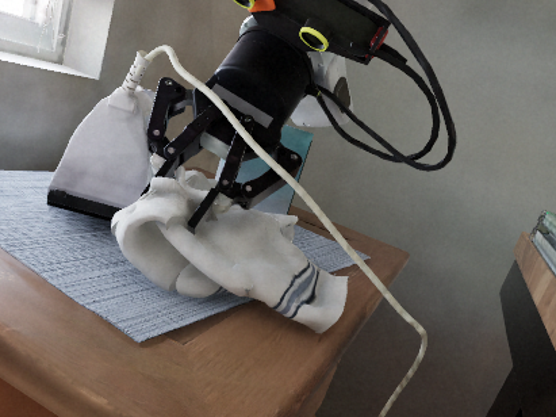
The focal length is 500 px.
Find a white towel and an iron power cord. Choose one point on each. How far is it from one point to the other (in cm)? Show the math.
White towel: at (234, 252), depth ≈ 40.0 cm
Iron power cord: at (390, 401), depth ≈ 50.8 cm
Gap across the image ≈ 21.6 cm
Depth gap = 50.8 - 40.0 = 10.8 cm
Total distance = √(gap across the image² + depth gap²) = √(21.6² + 10.8²) = 24.1 cm
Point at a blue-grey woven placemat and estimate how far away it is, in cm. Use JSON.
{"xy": [62, 247], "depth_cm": 42.6}
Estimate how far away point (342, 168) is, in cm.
110.2
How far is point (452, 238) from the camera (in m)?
1.031
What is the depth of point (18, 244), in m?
0.405
